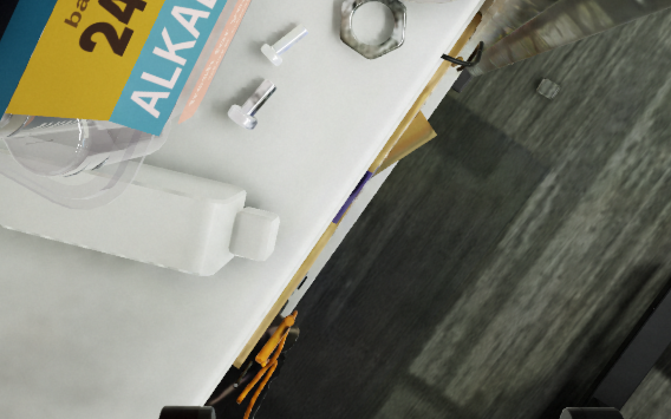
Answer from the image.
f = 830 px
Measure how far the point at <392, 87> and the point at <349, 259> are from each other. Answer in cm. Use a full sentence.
Between the point at <392, 87> and the point at <349, 259>, the distance is 142 cm.

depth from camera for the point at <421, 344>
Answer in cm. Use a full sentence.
Along the camera's viewing axis, the point at <421, 344> is 161 cm out.

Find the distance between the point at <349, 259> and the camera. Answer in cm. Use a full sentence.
The depth of the point at <349, 259> is 160 cm.

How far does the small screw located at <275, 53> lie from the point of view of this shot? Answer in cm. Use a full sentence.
The small screw located at <275, 53> sits 18 cm from the camera.

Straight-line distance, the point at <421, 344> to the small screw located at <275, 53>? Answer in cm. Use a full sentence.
The vector from the point at <421, 344> to the small screw located at <275, 53> has a length of 147 cm.

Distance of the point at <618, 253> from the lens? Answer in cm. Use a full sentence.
The distance from the camera to the point at <618, 253> comes out to 154 cm.

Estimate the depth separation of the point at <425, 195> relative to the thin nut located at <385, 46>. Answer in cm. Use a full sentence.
The range offset of the point at <425, 195> beyond the thin nut located at <385, 46> is 138 cm.

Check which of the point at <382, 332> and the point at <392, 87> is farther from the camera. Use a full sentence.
Comparing the point at <392, 87> and the point at <382, 332>, the more distant object is the point at <382, 332>.

